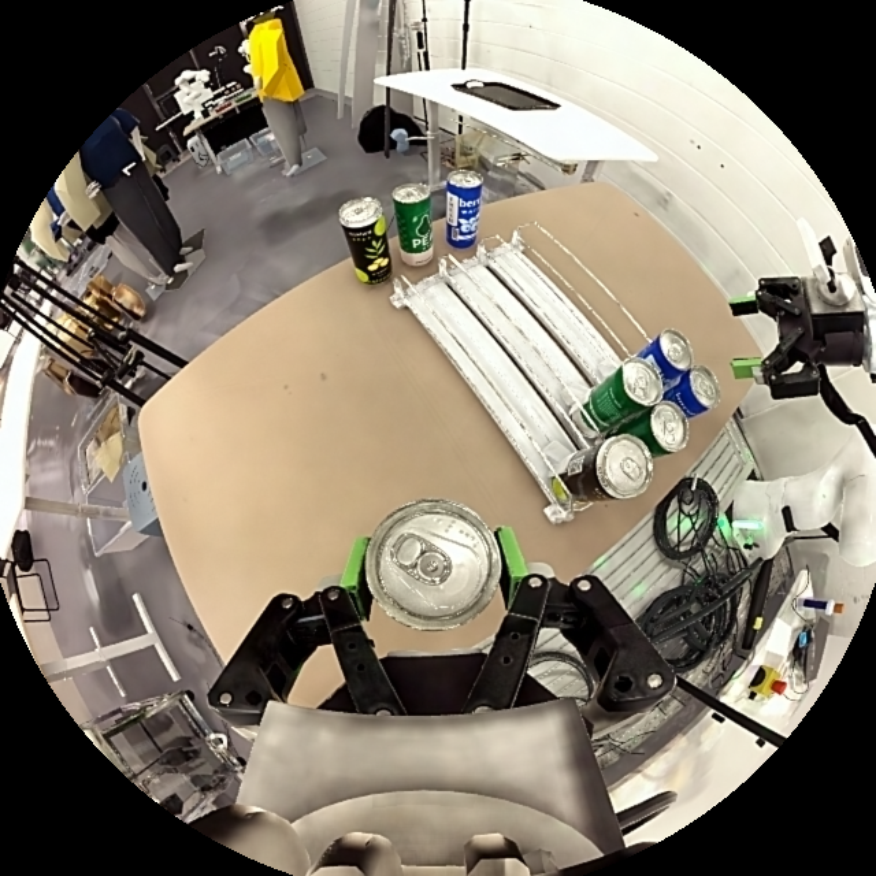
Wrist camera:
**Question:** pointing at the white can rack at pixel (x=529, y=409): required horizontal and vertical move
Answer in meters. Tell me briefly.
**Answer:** I'd say 0.123 m to the right and 0.014 m up.

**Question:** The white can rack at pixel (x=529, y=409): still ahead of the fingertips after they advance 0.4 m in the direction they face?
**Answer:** No.

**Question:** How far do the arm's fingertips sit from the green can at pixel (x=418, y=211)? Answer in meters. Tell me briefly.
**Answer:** About 0.401 m from the green can at pixel (x=418, y=211).

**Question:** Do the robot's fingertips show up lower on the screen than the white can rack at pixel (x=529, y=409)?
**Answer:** Yes.

